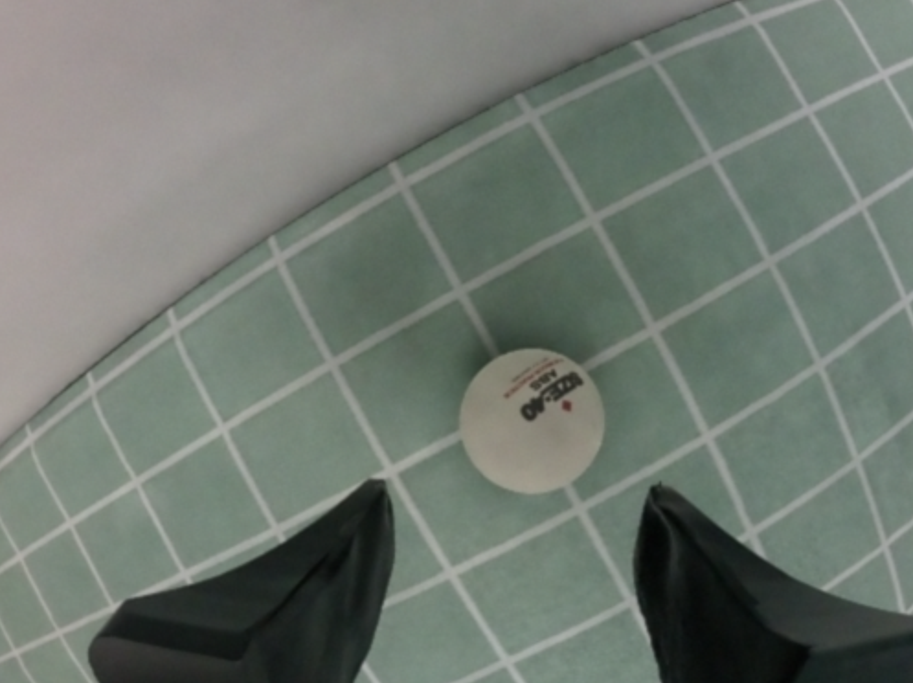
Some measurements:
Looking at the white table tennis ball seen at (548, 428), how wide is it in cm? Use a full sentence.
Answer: The breadth of the white table tennis ball seen at (548, 428) is about 3.8 cm.
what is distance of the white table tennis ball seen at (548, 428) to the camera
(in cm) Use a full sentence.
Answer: The scene depth at the white table tennis ball seen at (548, 428) is 13.6 cm.
